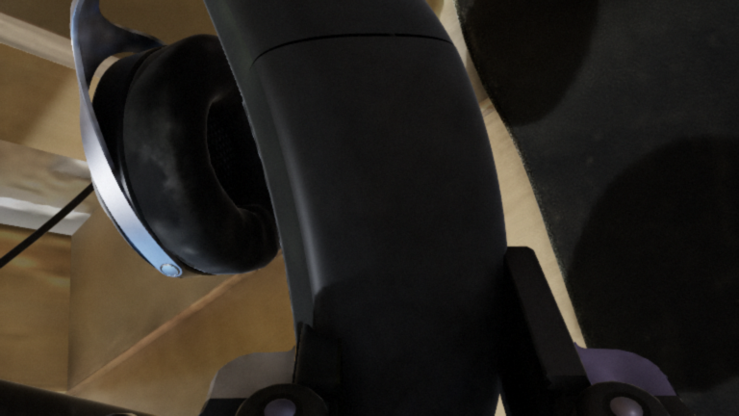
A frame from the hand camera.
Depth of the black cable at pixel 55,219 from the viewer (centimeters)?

Approximately 39.0 cm.

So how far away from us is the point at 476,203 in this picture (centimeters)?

Approximately 10.4 cm.

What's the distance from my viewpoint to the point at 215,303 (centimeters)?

Approximately 61.1 cm.

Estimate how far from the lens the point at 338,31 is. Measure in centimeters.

Approximately 9.6 cm.

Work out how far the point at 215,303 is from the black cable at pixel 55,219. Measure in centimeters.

Approximately 24.4 cm.

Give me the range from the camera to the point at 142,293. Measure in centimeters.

Approximately 69.3 cm.

